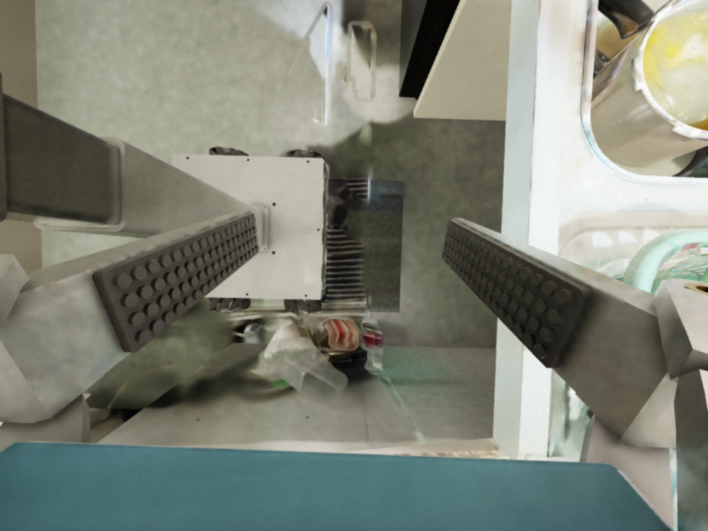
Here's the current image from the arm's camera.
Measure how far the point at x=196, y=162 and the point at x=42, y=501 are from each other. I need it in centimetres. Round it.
114 cm
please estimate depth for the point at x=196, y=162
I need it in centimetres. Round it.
90 cm
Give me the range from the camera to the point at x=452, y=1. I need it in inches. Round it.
28 in
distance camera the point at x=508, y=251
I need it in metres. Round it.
0.07 m
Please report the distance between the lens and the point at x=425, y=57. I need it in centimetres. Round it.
92 cm
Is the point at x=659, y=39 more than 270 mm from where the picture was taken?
Yes
